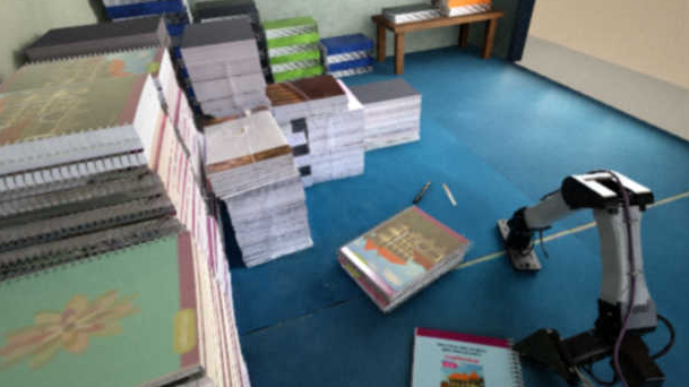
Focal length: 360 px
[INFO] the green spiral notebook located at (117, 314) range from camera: 43 cm
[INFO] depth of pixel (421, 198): 128 cm
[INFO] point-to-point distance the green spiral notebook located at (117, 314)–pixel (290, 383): 49 cm
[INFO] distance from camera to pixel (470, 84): 205 cm
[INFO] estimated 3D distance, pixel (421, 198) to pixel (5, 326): 109 cm
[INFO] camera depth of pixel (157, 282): 46 cm
